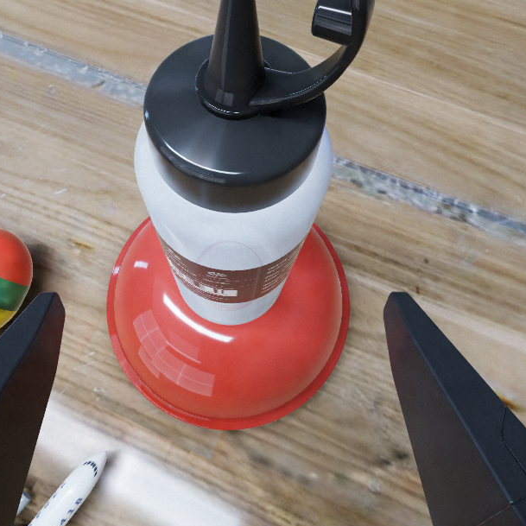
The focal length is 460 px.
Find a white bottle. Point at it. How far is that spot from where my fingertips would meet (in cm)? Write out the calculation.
Where the fingertips would meet: pixel (224, 302), depth ~ 12.3 cm
White bottle: pixel (218, 280), depth ~ 16.2 cm
Forward = object depth - fingertip depth = 16.2 - 12.3 = 3.9 cm
Right of the fingertips ~ -0.2 cm
Down from the fingertips ~ 0.0 cm
Total distance = sqrt(forward**2 + right**2 + down**2) = sqrt(3.9**2 + (-0.2)**2 + 0.0**2) = 3.9 cm
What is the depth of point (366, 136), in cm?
37.0
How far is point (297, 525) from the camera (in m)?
0.26
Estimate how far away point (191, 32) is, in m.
0.41
